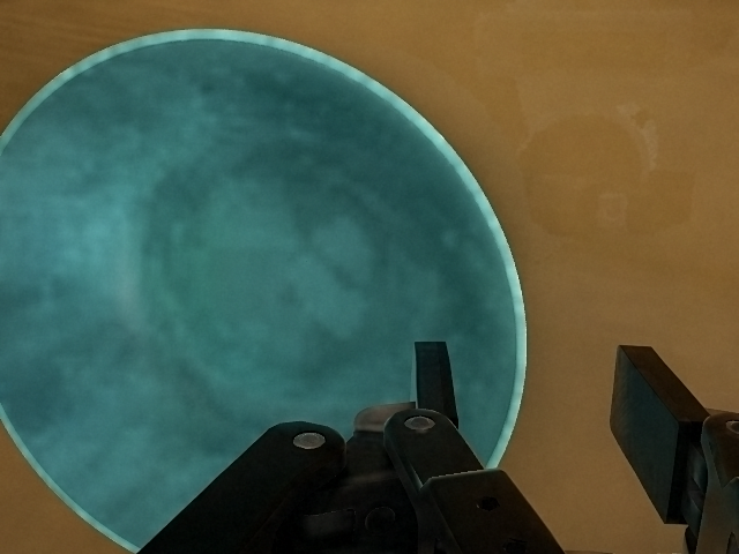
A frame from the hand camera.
Would point (118,237) be more than 20 cm from the camera in this shot?

yes

What depth would a depth sensor at the camera report for point (649,394) in centimetres?

roughly 15 cm

Estimate the camera's range to point (1,161). I need it in centimetres.

roughly 22 cm

Compute the depth of point (679,189) in camera coordinates. I need it in centimetres.

roughly 24 cm

Judge whether point (437,269) lies more than 50 cm away from the camera.

no

What is the Euclidean distance between point (310,425) and point (118,237) in centimetres?

roughly 18 cm

